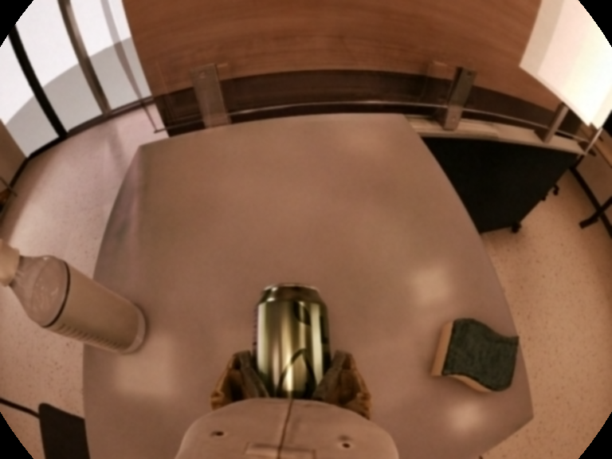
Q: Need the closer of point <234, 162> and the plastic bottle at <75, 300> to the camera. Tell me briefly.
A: It's the plastic bottle at <75, 300>.
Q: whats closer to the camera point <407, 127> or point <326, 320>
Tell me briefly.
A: Point <326, 320> is closer to the camera.
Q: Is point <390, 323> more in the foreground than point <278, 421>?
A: nope
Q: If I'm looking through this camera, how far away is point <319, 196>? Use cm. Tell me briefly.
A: About 34.7 centimeters.
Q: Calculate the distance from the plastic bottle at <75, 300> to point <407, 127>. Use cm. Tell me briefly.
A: Close to 58.4 centimeters.
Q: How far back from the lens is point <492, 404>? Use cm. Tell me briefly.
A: About 18.2 centimeters.
